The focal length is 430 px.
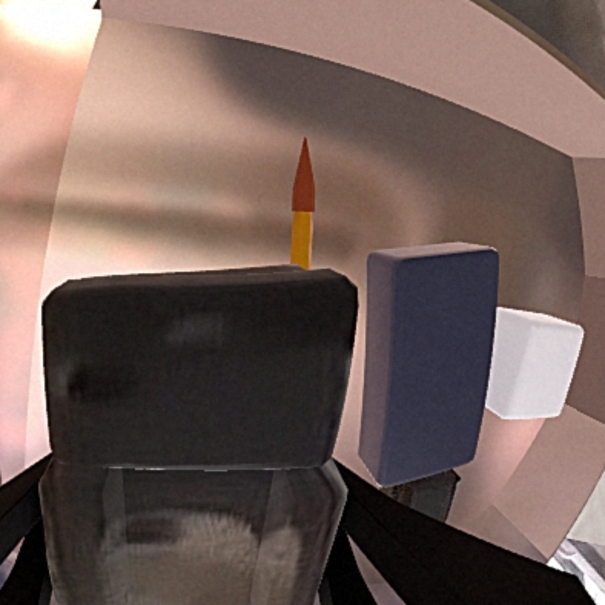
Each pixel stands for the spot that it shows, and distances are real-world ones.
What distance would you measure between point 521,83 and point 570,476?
0.185 metres

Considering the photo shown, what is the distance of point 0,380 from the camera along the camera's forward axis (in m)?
0.135

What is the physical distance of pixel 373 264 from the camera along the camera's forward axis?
15.2cm

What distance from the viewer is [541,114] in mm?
146

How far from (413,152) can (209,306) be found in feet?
0.405

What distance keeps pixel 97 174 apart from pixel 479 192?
0.153 meters

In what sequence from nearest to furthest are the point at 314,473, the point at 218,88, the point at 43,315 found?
the point at 43,315 → the point at 314,473 → the point at 218,88

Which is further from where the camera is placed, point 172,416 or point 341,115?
point 341,115

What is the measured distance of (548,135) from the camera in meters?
0.166

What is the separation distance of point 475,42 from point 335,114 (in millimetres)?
59

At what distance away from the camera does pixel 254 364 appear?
0.235 feet

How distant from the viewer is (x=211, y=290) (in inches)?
2.71

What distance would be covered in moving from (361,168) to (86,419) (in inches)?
5.02

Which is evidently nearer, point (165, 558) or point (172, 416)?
point (172, 416)

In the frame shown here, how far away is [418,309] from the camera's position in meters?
0.141

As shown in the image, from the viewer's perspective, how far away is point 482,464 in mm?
206

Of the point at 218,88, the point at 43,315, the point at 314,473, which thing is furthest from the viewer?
the point at 218,88

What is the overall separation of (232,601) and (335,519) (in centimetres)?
6.2

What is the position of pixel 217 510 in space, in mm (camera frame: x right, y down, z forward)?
(-19, 54, 99)

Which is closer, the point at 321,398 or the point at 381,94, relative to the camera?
the point at 321,398

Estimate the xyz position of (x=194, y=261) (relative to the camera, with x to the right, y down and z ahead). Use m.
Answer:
(-0.038, -0.014, 0.145)

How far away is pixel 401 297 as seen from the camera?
0.139 meters

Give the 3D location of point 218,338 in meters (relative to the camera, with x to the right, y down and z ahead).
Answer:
(-0.014, 0.006, 0.069)
